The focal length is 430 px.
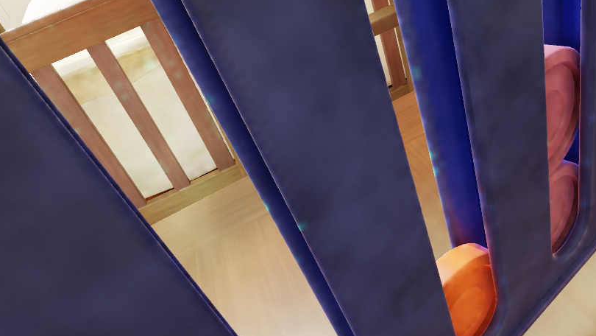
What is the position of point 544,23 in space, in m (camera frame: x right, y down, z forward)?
(0.053, -0.031, 0.092)

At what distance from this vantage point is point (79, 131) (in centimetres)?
79.2

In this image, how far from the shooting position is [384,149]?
61 mm

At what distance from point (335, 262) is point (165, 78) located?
2.711ft

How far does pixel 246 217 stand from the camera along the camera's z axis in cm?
28.1

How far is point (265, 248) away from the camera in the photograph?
0.249 m

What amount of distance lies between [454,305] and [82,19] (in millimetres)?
775

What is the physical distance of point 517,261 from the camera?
95mm

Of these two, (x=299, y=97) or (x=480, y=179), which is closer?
(x=299, y=97)

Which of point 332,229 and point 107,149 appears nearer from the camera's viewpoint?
point 332,229

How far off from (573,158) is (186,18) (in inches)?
4.26

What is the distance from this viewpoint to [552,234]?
0.114 meters

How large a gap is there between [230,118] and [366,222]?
0.025 meters

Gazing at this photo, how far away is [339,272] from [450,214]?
0.042 meters

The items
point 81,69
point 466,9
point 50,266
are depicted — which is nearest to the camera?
point 50,266

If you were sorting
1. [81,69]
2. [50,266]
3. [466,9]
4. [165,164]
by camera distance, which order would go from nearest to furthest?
1. [50,266]
2. [466,9]
3. [81,69]
4. [165,164]

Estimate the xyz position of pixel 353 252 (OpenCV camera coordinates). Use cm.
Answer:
(0.8, 1.3, 6.4)

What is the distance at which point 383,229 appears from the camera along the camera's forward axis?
2.60 inches

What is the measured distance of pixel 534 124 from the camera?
8.1 centimetres

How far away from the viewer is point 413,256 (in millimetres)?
73

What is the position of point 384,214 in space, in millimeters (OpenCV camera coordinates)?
(13, 7, 65)

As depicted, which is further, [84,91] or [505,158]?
[84,91]
